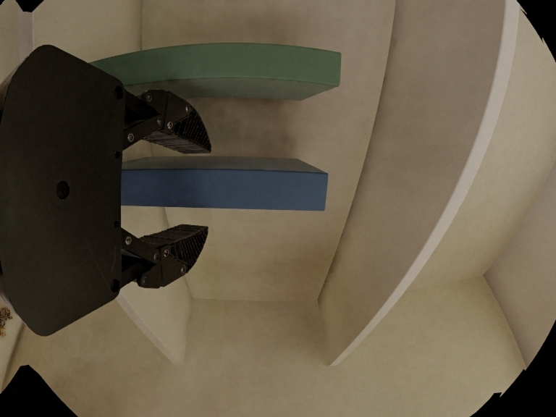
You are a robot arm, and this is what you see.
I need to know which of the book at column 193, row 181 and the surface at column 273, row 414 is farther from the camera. surface at column 273, row 414
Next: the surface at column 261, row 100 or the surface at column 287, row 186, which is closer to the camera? surface at column 287, row 186
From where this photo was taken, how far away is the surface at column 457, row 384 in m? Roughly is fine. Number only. 0.40
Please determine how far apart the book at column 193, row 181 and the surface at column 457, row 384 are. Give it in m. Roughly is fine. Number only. 0.81
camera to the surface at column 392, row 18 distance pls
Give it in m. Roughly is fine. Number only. 0.23
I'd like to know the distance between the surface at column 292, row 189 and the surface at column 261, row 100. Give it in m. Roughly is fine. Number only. 0.18
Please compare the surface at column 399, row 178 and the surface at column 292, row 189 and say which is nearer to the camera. surface at column 292, row 189
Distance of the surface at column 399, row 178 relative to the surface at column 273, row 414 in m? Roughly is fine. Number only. 0.53
